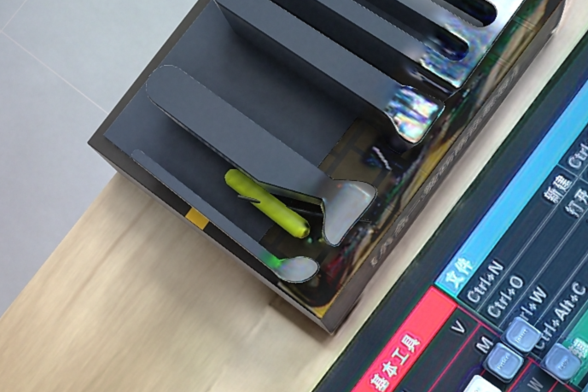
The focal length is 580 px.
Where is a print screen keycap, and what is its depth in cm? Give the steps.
Pixel: (502, 365)
Opposite edges: (494, 375), (512, 350)
Apparent span = sqrt((512 - 494)^2 + (375 - 350)^2) = 31 px
True span ≈ 1.7 cm
Depth = focal length * true span / apparent span = 580 * 1.7 / 31 = 31.8 cm
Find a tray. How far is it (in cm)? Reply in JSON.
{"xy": [206, 132], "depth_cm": 31.2}
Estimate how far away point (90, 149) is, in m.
1.269
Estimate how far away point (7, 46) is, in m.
1.359
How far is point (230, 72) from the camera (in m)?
0.357
